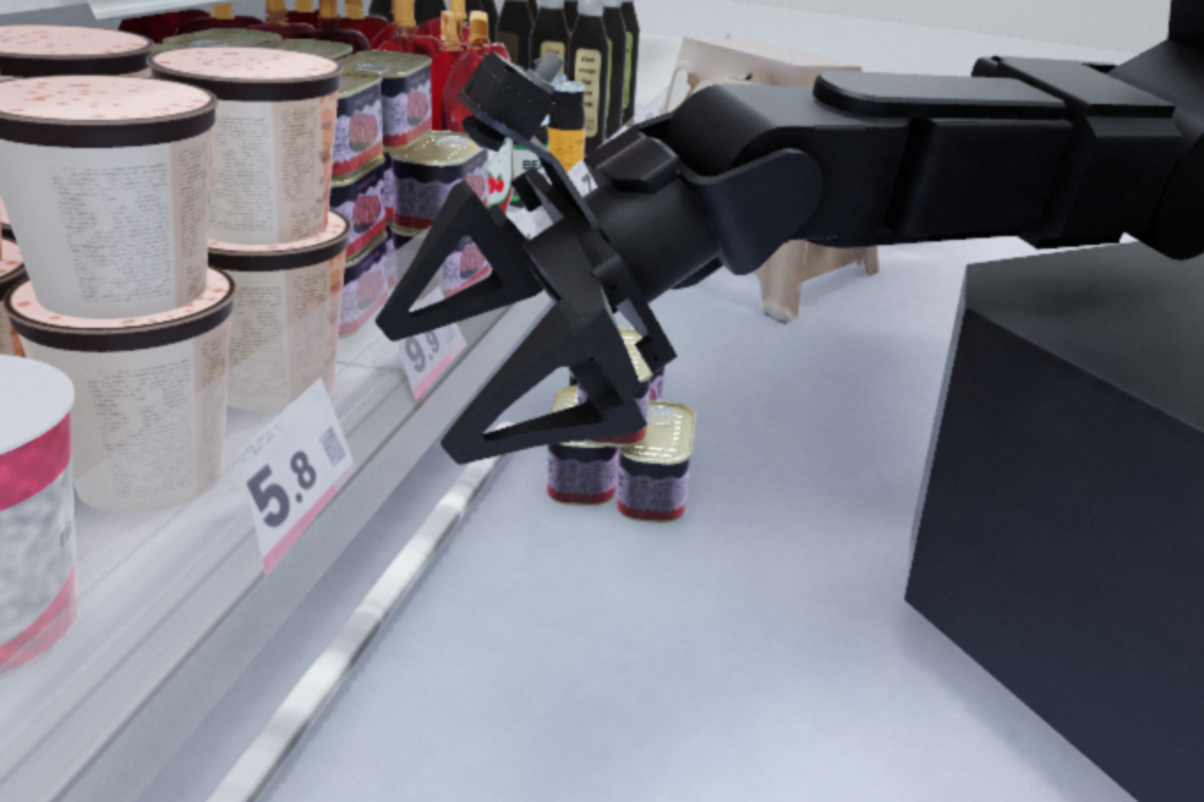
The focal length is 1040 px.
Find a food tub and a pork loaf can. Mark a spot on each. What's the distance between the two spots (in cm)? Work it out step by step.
Food tub: pixel (140, 233), depth ≈ 48.3 cm
Pork loaf can: pixel (663, 469), depth ≈ 78.7 cm
Difference in the image plane ≈ 25.9 cm
Depth difference = 78.7 - 48.3 = 30.4 cm
Distance = √(difference in the image plane² + depth difference²) = √(25.9² + 30.4²) = 39.9 cm
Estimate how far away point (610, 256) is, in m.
0.420
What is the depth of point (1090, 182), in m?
0.565
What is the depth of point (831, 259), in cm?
129.3
